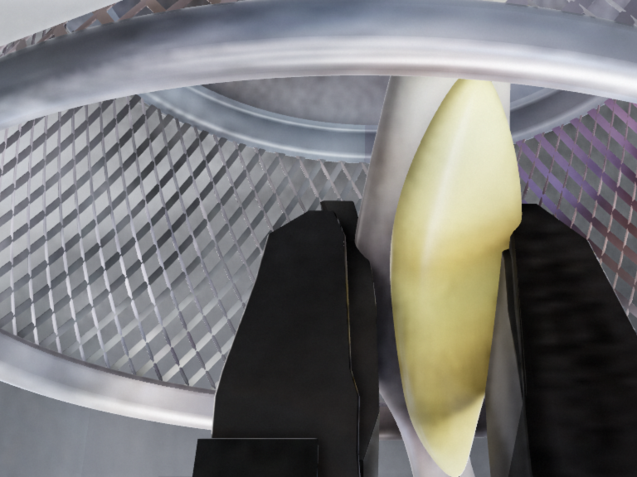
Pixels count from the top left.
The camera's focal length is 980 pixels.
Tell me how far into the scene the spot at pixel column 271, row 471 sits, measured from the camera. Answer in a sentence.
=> In this image, the depth of the spot at pixel column 271, row 471 is roughly 8.9 cm.
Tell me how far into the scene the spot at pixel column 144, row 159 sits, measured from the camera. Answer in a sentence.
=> In this image, the depth of the spot at pixel column 144, row 159 is roughly 18.5 cm.
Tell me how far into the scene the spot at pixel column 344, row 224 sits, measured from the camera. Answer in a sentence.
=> In this image, the depth of the spot at pixel column 344, row 224 is roughly 11.6 cm.
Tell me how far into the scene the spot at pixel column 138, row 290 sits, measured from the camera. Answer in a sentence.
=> In this image, the depth of the spot at pixel column 138, row 290 is roughly 15.1 cm.
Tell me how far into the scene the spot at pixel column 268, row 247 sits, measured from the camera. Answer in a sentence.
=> In this image, the depth of the spot at pixel column 268, row 247 is roughly 11.1 cm.
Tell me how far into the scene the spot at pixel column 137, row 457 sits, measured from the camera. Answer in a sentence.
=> In this image, the depth of the spot at pixel column 137, row 457 is roughly 23.4 cm.
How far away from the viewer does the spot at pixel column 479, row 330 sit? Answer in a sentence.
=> From the lens, the spot at pixel column 479, row 330 is about 11.8 cm away.
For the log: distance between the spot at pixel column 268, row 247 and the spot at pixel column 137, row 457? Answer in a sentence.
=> Measured point to point, the spot at pixel column 268, row 247 and the spot at pixel column 137, row 457 are 13.8 cm apart.
